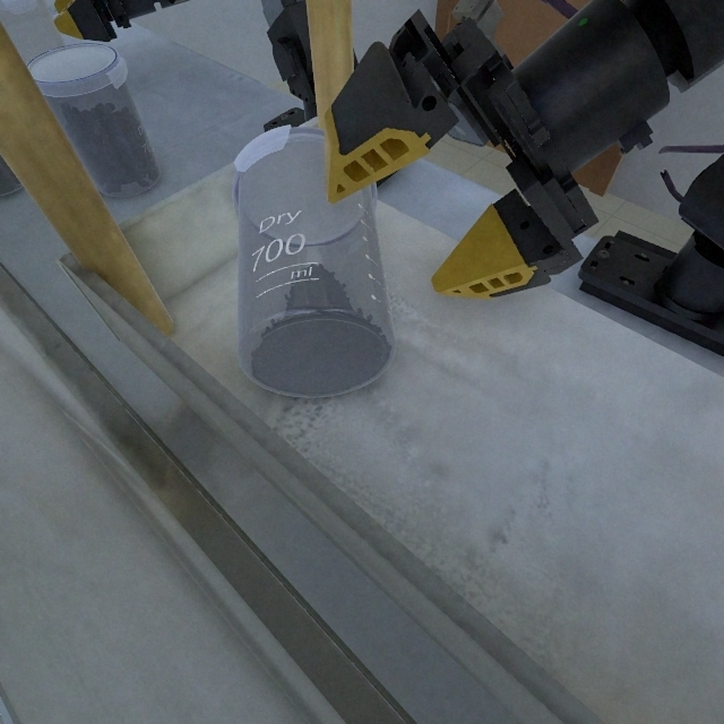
checking depth order, pixel (600, 213) or the clear jar @ (315, 290) nearer the camera?
(A) pixel (600, 213)
(B) the clear jar @ (315, 290)

(B)

checking depth order, pixel (574, 93) or pixel (430, 240) nearer the camera?
(A) pixel (430, 240)
(B) pixel (574, 93)

(B)

checking depth order, pixel (248, 551) or pixel (602, 686) nearer the camera?
(A) pixel (248, 551)
(B) pixel (602, 686)

(B)

